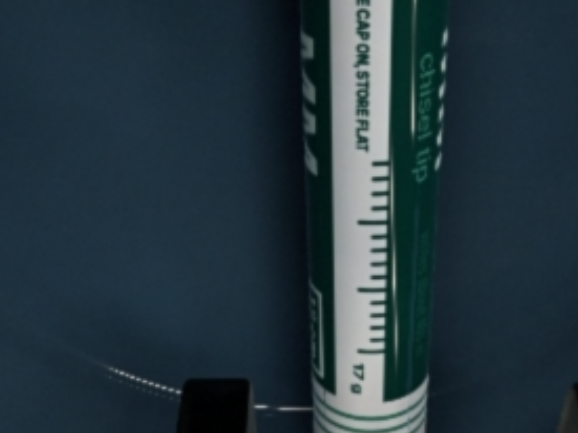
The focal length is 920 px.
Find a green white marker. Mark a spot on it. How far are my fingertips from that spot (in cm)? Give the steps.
Where the fingertips would meet: at (406, 427), depth ≈ 10.5 cm
Green white marker: at (368, 320), depth ≈ 12.2 cm
Forward = object depth − fingertip depth = 12.2 − 10.5 = 1.7 cm
Right of the fingertips ≈ -0.4 cm
Down from the fingertips ≈ -1.2 cm
Total distance = √(forward² + right² + down²) = √(1.7² + (-0.4)² + (-1.2)²) = 2.1 cm
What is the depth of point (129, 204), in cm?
13.4
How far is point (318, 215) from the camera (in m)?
0.118
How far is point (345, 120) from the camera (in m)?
0.107
